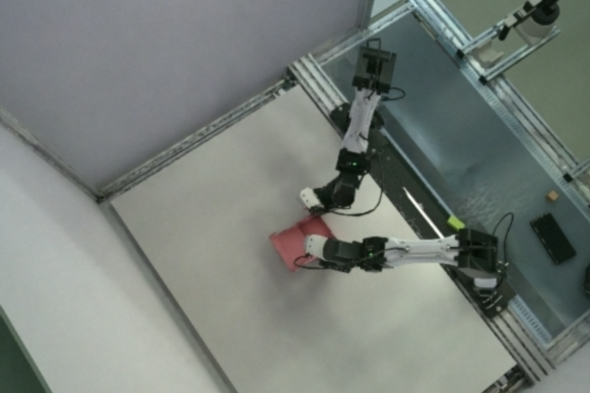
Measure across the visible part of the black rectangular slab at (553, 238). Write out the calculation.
Actual span: about 15.7 cm
Endpoints: (539, 216), (566, 259)
Span in pixels = sqrt((566 - 539)^2 + (259 - 216)^2) = 51 px
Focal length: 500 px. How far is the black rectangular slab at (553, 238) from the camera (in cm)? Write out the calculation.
Distance from the camera = focal length * actual span / span in pixels = 500 * 15.7 / 51 = 153.9 cm
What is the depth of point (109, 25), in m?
1.045
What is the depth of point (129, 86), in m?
1.246
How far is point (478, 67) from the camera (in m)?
1.694
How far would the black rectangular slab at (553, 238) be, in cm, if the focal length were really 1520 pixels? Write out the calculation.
Distance from the camera = focal length * actual span / span in pixels = 1520 * 15.7 / 51 = 467.9 cm
